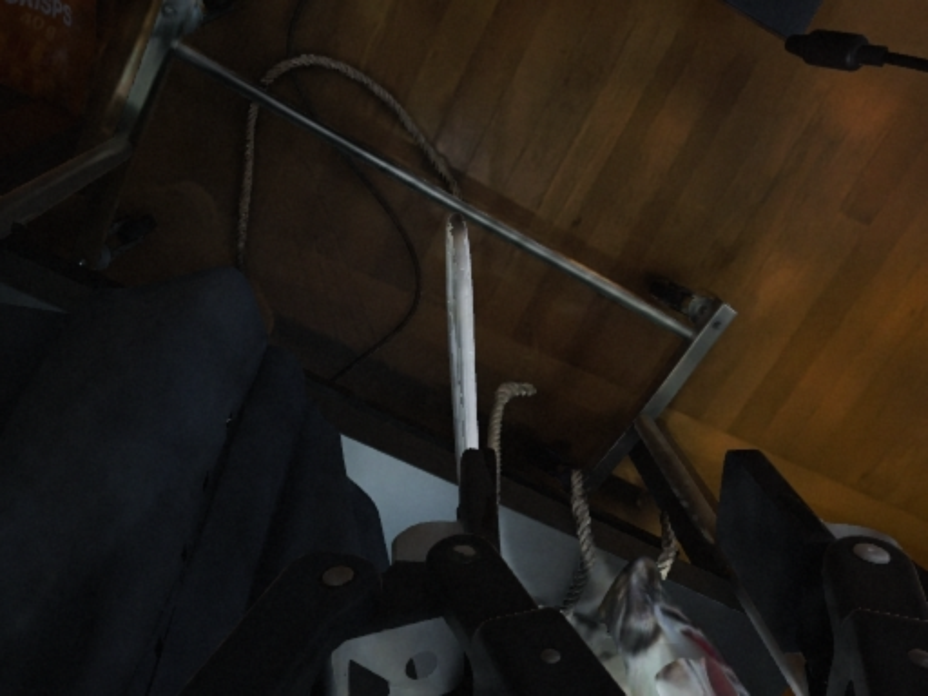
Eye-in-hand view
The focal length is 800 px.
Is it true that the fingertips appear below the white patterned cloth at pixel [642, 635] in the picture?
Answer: no
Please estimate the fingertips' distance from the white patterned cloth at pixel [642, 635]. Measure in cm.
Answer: 39.2 cm
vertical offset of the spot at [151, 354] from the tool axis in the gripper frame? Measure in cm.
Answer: down 2.7 cm
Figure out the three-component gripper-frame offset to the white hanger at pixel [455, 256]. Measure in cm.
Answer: left 3.1 cm, then up 3.5 cm, then forward 7.8 cm
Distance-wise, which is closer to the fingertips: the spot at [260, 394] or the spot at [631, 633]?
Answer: the spot at [260, 394]
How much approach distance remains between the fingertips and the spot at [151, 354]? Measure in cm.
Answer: 18.1 cm
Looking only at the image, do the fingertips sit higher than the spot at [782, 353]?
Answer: no
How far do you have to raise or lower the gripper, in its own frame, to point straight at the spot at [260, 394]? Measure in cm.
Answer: down 6.5 cm
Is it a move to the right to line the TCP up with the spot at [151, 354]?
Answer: no
